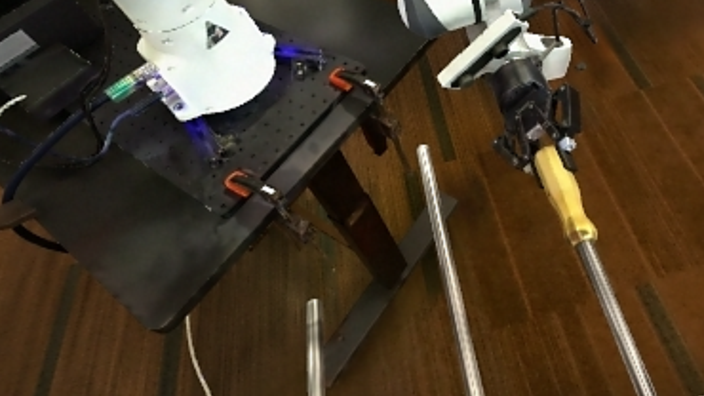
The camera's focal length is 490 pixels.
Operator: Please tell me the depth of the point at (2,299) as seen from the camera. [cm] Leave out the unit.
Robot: 182.3
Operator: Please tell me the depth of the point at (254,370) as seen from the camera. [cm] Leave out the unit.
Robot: 145.0
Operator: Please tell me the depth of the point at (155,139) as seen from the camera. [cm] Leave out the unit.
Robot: 82.4
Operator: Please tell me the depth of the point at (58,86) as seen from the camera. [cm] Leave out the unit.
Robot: 89.7
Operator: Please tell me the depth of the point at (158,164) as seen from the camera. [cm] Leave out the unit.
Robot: 79.4
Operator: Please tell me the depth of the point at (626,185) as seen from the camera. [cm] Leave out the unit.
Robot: 133.0
